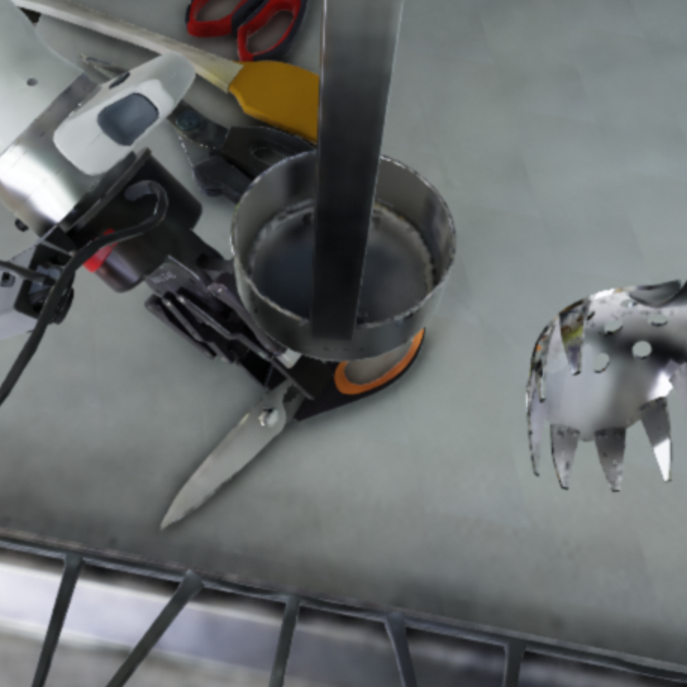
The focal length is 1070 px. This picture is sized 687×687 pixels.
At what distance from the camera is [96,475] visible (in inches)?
26.68

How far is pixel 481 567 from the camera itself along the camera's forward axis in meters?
0.66

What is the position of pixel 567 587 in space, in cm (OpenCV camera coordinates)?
(13.8, 15.0, 65.8)

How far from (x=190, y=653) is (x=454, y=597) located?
0.16m

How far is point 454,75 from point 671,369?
0.58 m

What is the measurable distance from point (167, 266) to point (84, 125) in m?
0.10

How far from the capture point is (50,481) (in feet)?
2.21

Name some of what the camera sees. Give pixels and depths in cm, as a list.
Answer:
- metal ladle (338, 215): 21.7 cm
- metal pasta spoon (599, 418): 33.2 cm

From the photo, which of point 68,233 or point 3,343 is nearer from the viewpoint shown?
point 68,233

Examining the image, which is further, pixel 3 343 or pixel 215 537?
pixel 3 343

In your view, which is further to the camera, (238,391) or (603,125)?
(603,125)

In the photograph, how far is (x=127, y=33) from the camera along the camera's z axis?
32.53 inches

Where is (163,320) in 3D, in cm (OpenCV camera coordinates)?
(-11.9, -1.5, 70.3)

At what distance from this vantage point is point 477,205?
78.9 cm

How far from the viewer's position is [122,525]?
0.66m

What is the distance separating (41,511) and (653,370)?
0.46 metres

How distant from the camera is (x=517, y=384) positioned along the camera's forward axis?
2.367 ft

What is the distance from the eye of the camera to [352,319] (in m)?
0.25
